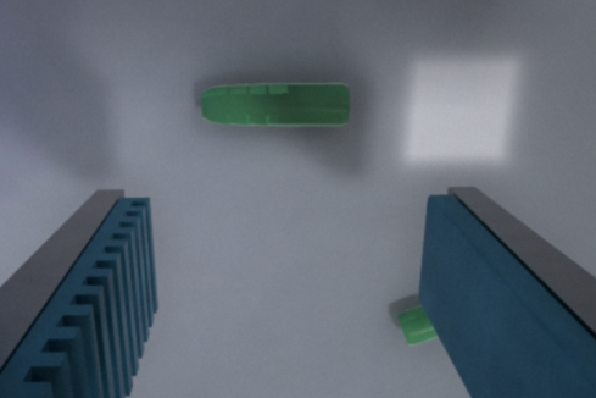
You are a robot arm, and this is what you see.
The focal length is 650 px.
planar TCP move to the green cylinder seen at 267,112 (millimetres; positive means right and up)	[-2, +15]
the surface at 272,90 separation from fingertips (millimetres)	30
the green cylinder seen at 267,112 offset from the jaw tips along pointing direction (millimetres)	22
